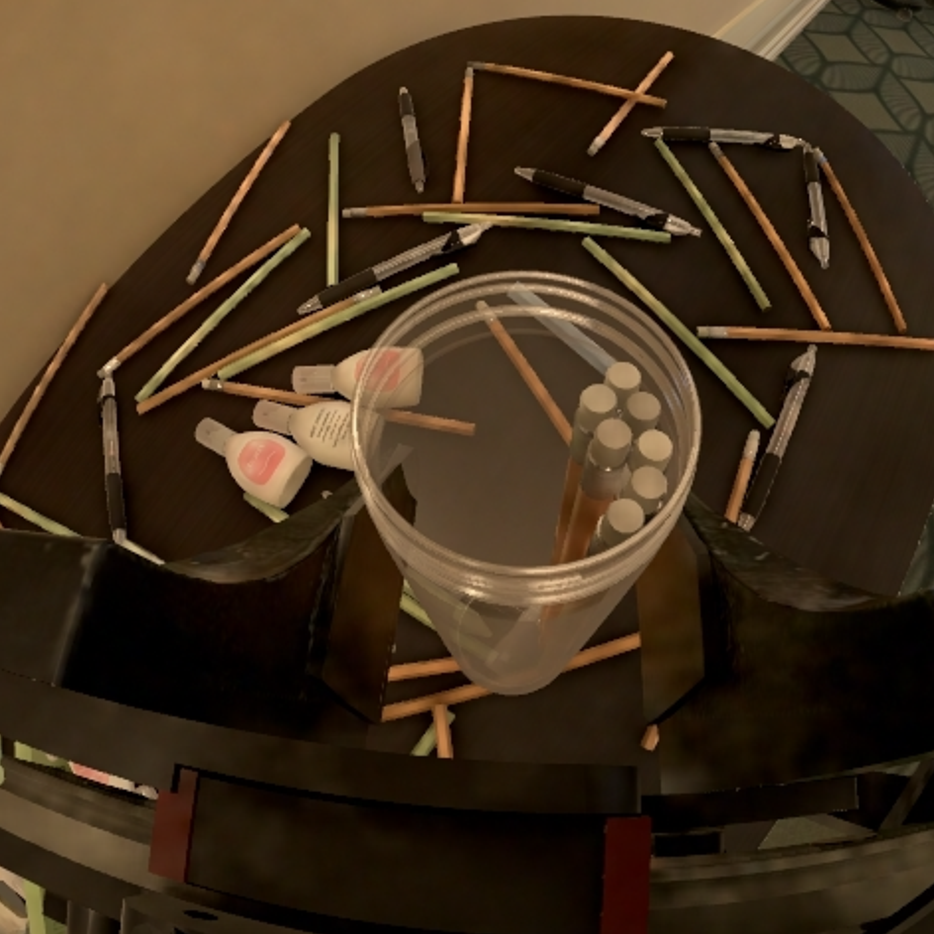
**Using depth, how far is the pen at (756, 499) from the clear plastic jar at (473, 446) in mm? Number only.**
216

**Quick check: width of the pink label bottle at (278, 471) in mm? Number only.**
37

